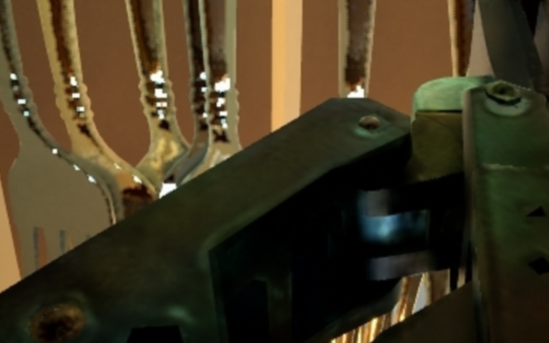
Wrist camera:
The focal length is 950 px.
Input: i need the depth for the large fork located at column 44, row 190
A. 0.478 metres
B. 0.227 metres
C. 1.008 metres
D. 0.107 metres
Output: B.
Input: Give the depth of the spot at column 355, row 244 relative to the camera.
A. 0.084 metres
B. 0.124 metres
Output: B.
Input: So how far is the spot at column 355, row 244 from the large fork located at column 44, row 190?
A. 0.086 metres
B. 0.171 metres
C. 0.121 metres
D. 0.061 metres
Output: C.
